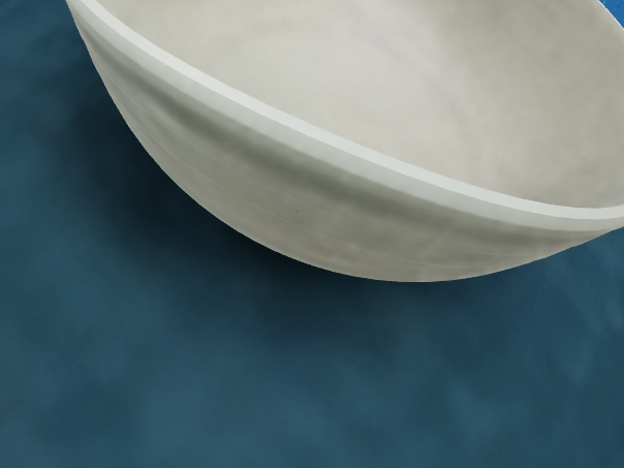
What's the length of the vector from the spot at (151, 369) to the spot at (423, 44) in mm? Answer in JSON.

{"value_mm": 115}

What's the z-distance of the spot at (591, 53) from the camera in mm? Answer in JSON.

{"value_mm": 81}

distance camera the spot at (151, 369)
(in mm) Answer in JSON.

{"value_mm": 73}

